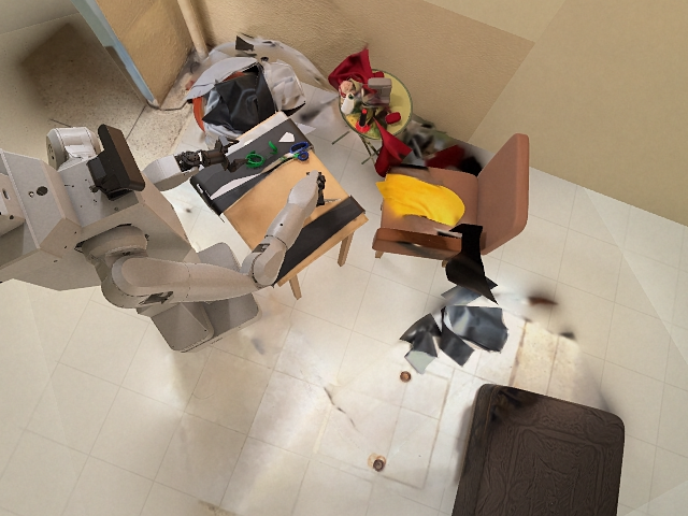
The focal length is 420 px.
Question: Kindly provide the distance between the surface at (x=464, y=270) and the yellow cloth seen at (x=439, y=206). Answer in m.
Answer: Around 0.38 metres

Question: What's the depth to the yellow cloth seen at (x=439, y=206)? Answer in m.
Answer: Around 2.30 metres

Question: distance camera the scrap seen at (x=431, y=338)
Answer in m.
Answer: Around 2.63 metres

Question: Q: distance between the long black fabric strip seen at (x=210, y=176) and the scrap seen at (x=431, y=338)? Answer in m.
Answer: Around 1.64 metres

